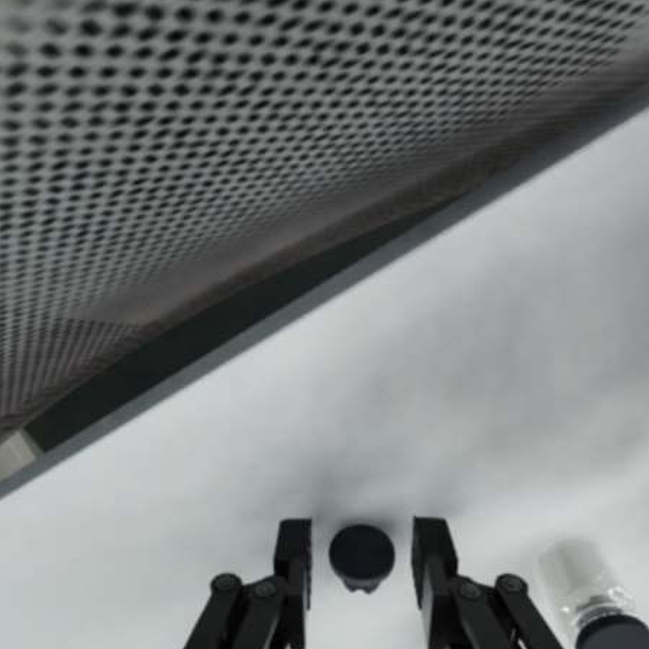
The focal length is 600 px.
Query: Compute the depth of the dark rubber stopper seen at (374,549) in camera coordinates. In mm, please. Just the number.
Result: 167
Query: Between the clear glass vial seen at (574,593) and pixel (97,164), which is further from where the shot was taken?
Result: clear glass vial seen at (574,593)
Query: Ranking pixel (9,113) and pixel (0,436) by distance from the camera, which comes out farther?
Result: pixel (0,436)
